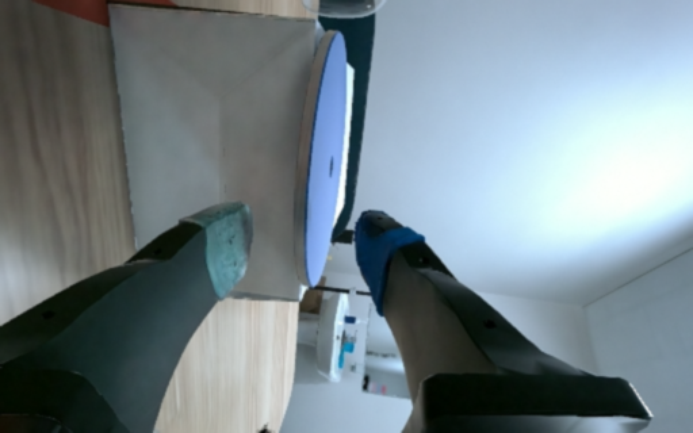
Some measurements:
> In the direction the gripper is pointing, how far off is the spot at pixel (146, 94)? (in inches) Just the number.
1.3
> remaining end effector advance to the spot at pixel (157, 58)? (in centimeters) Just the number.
3.6
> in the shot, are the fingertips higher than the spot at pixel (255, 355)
yes
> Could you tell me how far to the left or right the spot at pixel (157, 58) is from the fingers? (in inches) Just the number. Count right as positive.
-2.2
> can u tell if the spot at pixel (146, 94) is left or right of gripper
left
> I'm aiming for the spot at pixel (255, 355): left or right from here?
left
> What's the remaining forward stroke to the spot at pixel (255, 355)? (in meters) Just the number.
0.100
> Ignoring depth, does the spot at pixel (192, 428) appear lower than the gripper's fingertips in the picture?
yes
